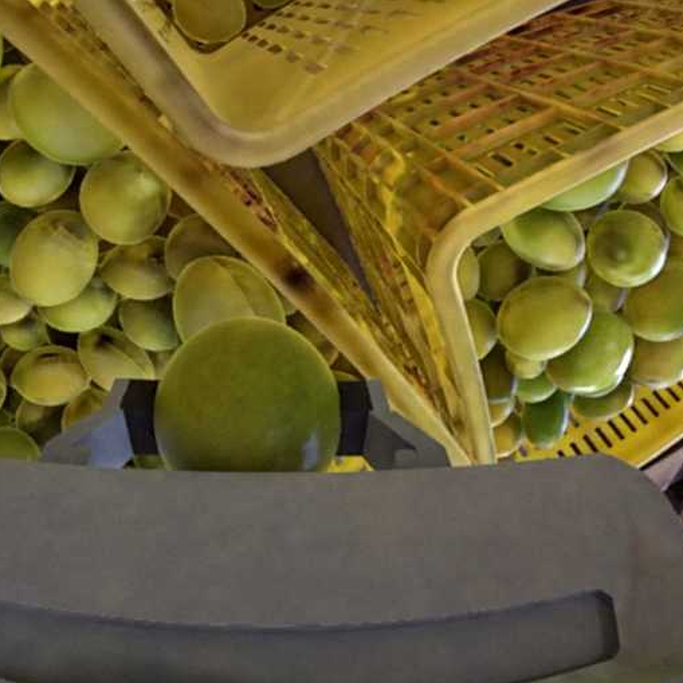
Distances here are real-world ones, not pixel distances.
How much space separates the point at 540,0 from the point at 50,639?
0.237 m

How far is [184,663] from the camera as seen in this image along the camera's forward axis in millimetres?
70

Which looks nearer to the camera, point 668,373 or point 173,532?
point 173,532

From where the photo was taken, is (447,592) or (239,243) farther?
(239,243)

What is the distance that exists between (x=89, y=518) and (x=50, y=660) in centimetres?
3.1

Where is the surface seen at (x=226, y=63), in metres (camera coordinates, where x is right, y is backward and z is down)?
(-0.069, -0.287, -0.176)

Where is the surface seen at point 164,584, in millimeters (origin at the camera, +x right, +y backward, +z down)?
(-30, -80, 43)

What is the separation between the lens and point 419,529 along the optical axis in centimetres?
9.6

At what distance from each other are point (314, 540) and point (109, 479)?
4.5cm

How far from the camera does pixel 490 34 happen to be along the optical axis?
160 millimetres

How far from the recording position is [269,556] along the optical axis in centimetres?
8.8

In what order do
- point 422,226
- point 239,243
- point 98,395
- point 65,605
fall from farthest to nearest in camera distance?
point 98,395
point 422,226
point 239,243
point 65,605

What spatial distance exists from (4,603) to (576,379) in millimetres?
358

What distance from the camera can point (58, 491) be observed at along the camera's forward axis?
3.68 inches

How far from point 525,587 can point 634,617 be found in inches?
0.92

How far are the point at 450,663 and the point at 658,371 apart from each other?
392 mm

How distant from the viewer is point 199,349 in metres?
0.131

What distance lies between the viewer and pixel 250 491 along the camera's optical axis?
0.101 meters

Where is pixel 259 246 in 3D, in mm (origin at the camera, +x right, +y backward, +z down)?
(-30, -186, -35)

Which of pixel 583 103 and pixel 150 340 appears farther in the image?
pixel 150 340

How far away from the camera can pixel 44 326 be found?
0.330 metres

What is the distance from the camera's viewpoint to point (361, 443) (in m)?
0.148

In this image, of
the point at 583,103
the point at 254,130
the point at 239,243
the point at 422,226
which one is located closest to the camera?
the point at 254,130
